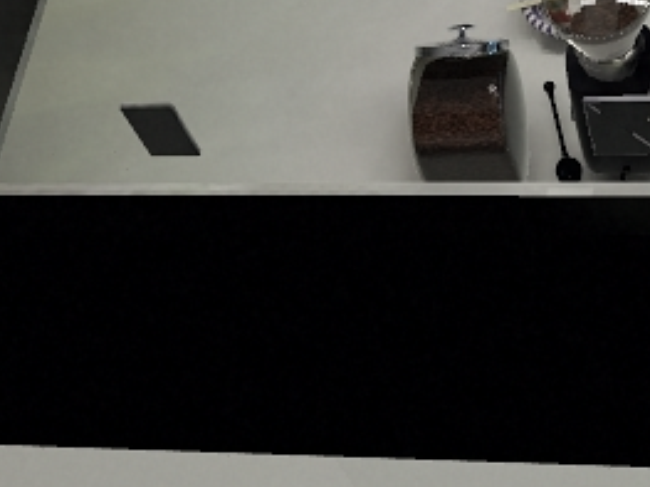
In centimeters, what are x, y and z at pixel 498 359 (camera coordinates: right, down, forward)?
(27.3, 18.3, 255.5)

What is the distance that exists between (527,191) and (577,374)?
57.0 centimetres

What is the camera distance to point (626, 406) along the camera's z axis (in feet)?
8.676

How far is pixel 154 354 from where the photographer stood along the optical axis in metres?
2.737

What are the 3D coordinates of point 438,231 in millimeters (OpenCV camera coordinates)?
(155, -16, 2201)

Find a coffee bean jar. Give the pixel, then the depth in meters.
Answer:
(458, 124), 2.073 meters

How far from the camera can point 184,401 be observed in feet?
9.529

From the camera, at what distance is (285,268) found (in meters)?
2.381

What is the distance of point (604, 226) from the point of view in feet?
6.950

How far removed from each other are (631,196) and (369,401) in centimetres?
87.1

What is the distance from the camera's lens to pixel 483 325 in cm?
245.2

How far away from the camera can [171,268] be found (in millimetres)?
2437

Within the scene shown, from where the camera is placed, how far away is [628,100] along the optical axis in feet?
6.086
